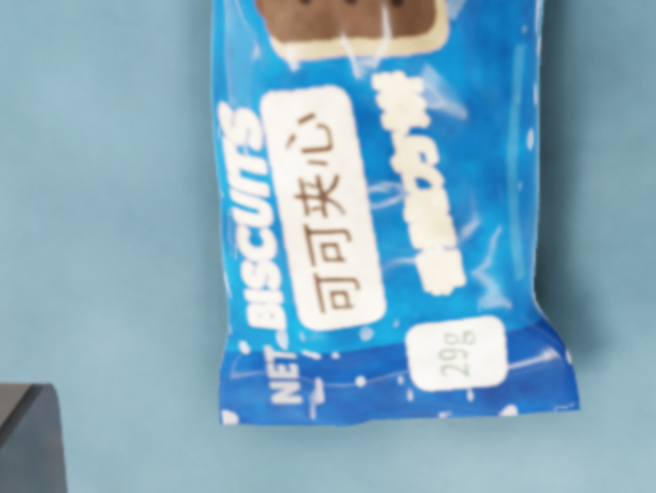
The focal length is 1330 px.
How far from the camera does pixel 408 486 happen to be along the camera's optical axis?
0.802 feet

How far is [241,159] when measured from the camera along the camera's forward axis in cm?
20.5

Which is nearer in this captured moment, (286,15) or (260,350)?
(286,15)

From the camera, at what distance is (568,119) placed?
22.4 cm

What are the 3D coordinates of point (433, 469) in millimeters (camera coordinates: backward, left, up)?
(-243, -19, -41)

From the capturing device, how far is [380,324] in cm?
21.5

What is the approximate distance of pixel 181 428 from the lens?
0.244 metres

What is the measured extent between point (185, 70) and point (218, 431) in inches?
2.58

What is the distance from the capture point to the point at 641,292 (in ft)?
0.758

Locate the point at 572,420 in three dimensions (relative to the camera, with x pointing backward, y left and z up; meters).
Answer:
(-0.239, -0.044, -0.032)

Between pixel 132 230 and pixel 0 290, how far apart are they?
0.026 meters

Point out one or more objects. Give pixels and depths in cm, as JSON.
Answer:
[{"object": "blue cookie packet", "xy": [333, 226], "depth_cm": 20.6}]

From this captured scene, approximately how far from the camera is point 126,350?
0.240 m

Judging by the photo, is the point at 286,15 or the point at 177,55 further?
the point at 177,55

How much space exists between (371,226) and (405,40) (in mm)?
29

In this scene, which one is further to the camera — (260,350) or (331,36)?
(260,350)

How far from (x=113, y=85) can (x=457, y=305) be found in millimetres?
68

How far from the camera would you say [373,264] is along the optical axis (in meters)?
0.208
